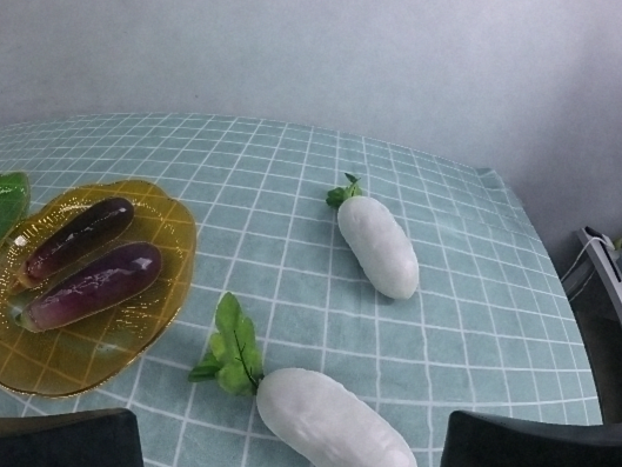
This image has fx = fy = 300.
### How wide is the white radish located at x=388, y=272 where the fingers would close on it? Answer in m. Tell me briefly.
About 0.052 m across.

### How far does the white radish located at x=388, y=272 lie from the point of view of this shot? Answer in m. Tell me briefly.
I'd say 0.257 m.

